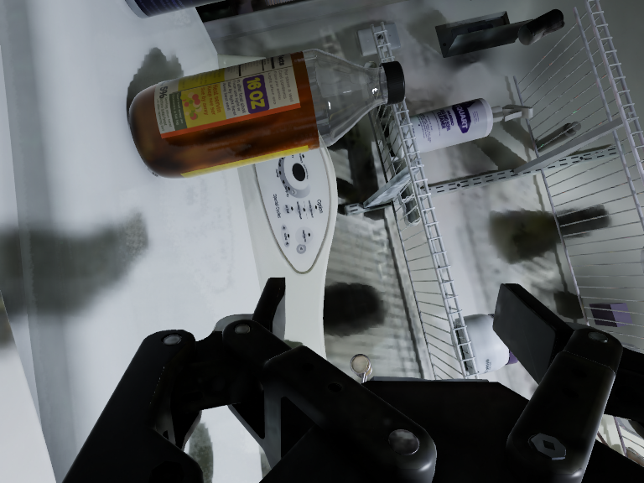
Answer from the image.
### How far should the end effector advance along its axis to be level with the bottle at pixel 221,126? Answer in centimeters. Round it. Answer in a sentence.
Along where the gripper points, the separation between its tips and the bottle at pixel 221,126 is 11 cm.

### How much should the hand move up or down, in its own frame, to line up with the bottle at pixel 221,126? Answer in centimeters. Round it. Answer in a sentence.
The up/down move of the end effector in its own frame that lines it up with the bottle at pixel 221,126 is 6 cm up.

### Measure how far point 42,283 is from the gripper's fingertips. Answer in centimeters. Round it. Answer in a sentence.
The distance from the fingertips to point 42,283 is 16 cm.

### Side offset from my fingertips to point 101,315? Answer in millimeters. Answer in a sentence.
The lateral move that lines the hand up with point 101,315 is 134 mm to the left.

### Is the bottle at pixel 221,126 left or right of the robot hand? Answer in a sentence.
From the hand's current position, the bottle at pixel 221,126 is to the left.

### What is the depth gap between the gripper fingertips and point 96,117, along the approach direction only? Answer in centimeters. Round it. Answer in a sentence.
The along-axis distance from the fingertips to point 96,117 works out to 7 cm.

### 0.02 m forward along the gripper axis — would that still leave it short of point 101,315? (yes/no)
no

